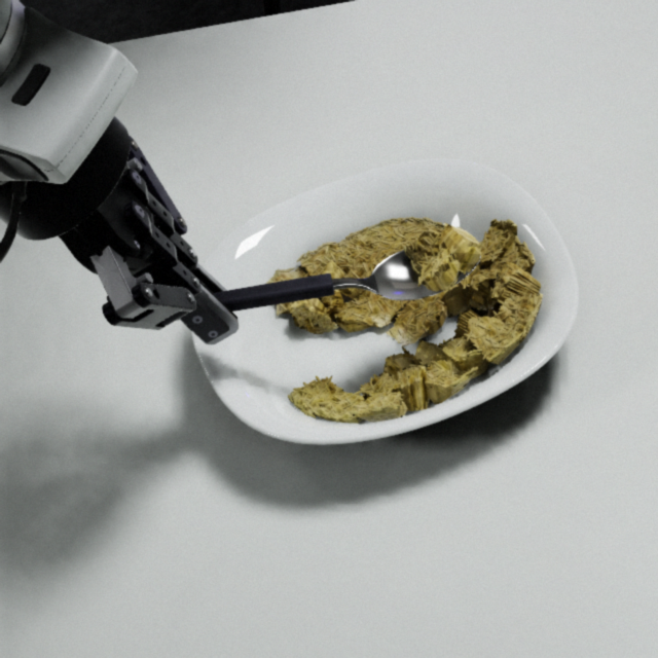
<question>From this vantage point, how far off is the black-handled spoon located at x=389, y=286?</question>
<answer>95.5 centimetres</answer>
<question>I need the actual distance from the black-handled spoon located at x=389, y=286 to the spot at x=288, y=638, not the on-screen one.</question>
<answer>19.9 centimetres</answer>
<question>How far is the spot at x=363, y=95 located from the spot at x=306, y=32?</question>
<answer>9.3 centimetres</answer>
<question>Using depth, how far is the spot at x=544, y=92 from the spot at x=475, y=243?</question>
<answer>24.2 centimetres</answer>
<question>please estimate depth for the spot at x=288, y=638</question>
<answer>88.1 centimetres</answer>
<question>Tell me by how much the spot at x=306, y=32 is farther from the camera than the spot at x=525, y=266.</question>
<answer>26.8 centimetres</answer>
<question>From the camera's point of view, is the spot at x=544, y=92 more than 46 centimetres away? Yes or no?</question>
<answer>yes</answer>
<question>How far is it from the spot at x=254, y=174 over to the spot at x=525, y=266?</question>
<answer>23.9 centimetres</answer>
